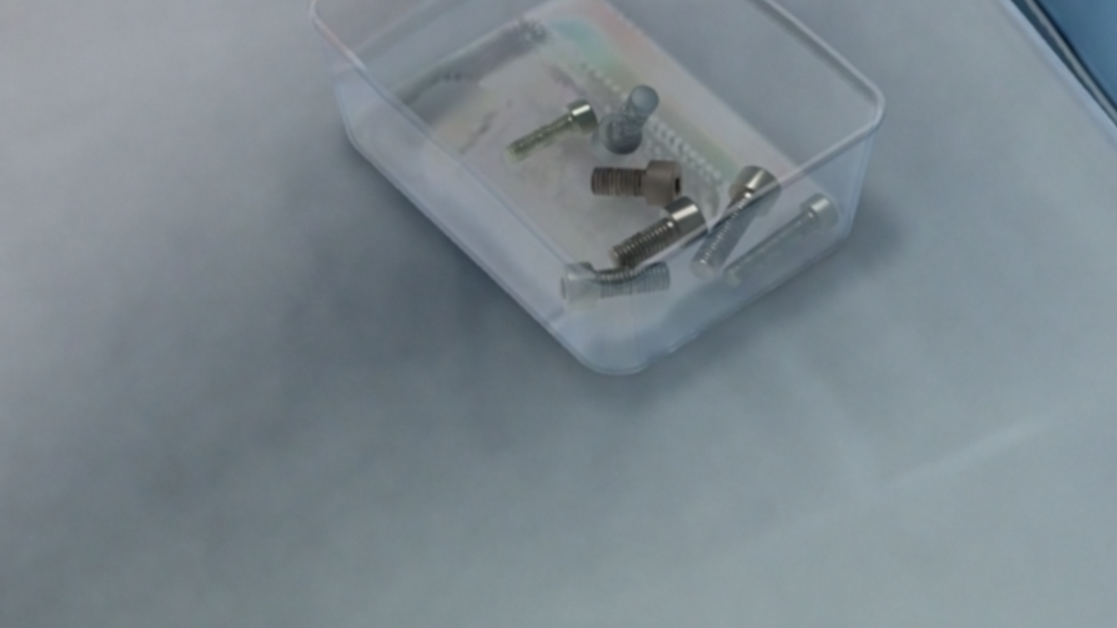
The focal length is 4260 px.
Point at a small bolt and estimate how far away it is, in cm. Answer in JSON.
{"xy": [577, 115], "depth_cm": 118.2}
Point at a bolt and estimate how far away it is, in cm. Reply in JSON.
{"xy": [615, 132], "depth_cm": 117.0}
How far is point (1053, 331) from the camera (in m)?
1.143
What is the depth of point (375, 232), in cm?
116.9
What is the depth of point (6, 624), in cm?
107.6
